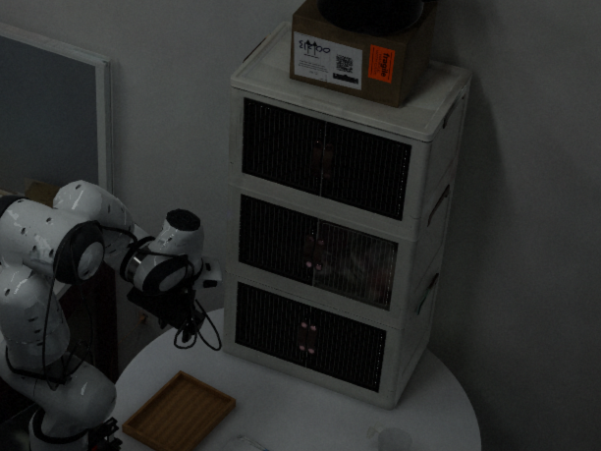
### camera distance: the wooden tray at x=202, y=385 less than point x=19, y=430?
[1] Yes [2] No
2

### From where the camera is, is point x=386, y=383 the more distant one compared to point x=173, y=222?
[1] Yes [2] No
1

### I want to know how far point x=548, y=168 is from the camera.
[1] 3.01 m [2] 4.28 m
1

### what depth is the clear plastic cup at x=389, y=447 at
[1] 0.53 m [2] 3.08 m [3] 1.71 m [4] 0.95 m
2

### So how far away from us is point x=49, y=338 in this picture?
[1] 2.21 m [2] 0.66 m [3] 1.21 m
1

### distance from camera to point x=66, y=360?
[1] 2.34 m [2] 1.34 m
1

### I want to know how far point x=193, y=379 is from the camera.
[1] 6.76 m [2] 3.21 m
2

